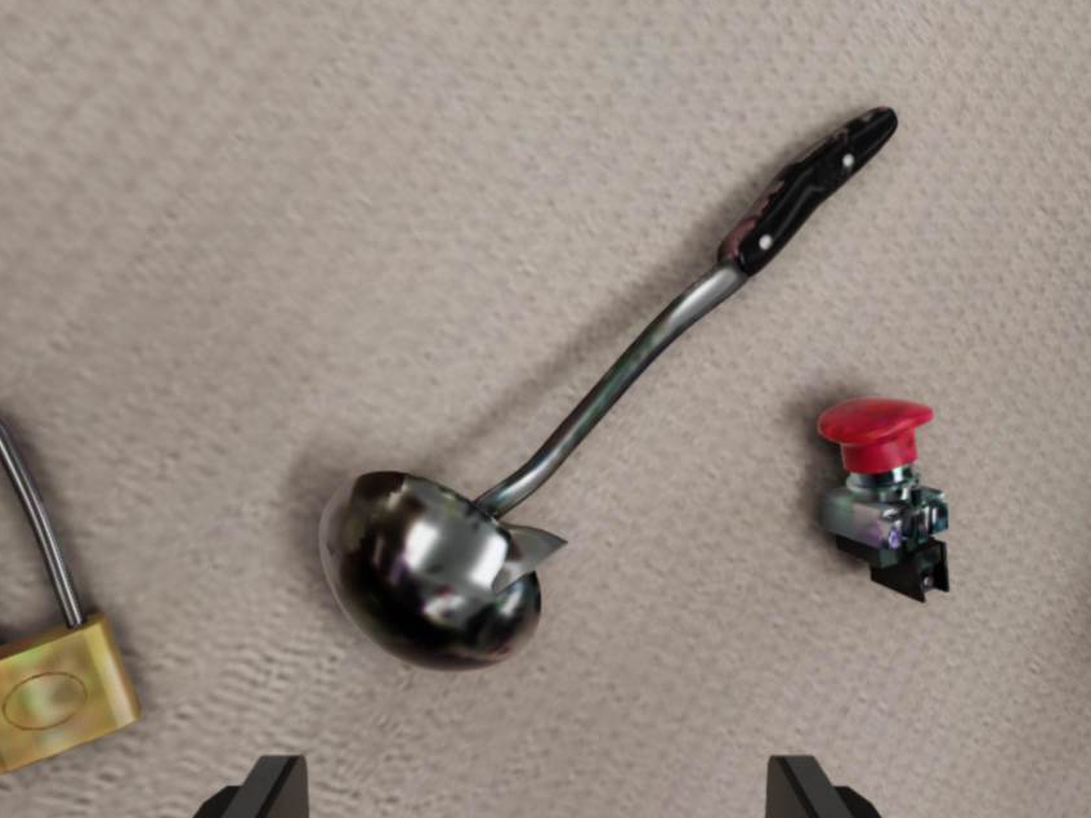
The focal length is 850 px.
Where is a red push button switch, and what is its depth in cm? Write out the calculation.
Position in the image: (902, 528)
Edges: (881, 396), (884, 586)
Span in pixels = sqrt((884 - 881)^2 + (586 - 396)^2) = 190 px
Actual span: about 7.5 cm
Distance from the camera = focal length * actual span / span in pixels = 850 * 7.5 / 190 = 33.6 cm
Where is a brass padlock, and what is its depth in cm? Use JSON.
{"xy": [59, 674], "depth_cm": 23.1}
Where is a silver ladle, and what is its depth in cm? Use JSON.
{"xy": [459, 559], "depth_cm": 23.5}
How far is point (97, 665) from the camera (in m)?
0.236
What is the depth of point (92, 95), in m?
0.232
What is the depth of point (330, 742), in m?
0.276
